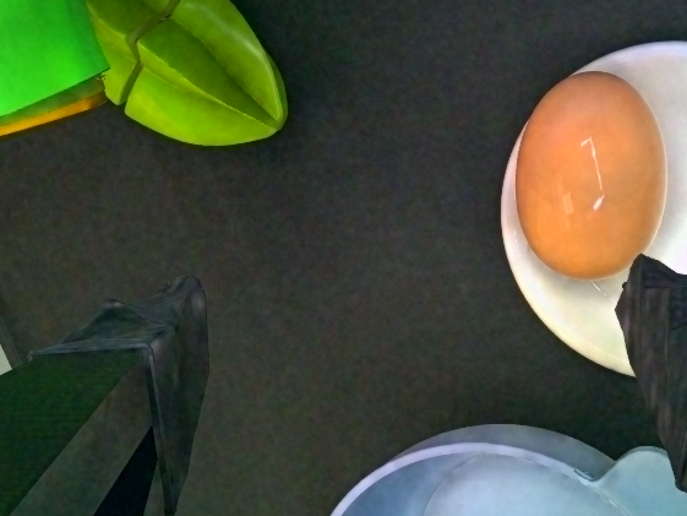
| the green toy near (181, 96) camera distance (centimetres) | 36.3 |
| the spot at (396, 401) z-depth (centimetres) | 38.6 |
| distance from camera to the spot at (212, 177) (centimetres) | 39.9 |
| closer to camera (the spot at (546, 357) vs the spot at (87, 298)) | spot at (546, 357) |
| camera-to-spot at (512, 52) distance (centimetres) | 34.7 |
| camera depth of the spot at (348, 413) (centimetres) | 39.5 |
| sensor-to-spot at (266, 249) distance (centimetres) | 39.6 |
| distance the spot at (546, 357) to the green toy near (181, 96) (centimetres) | 14.5 |
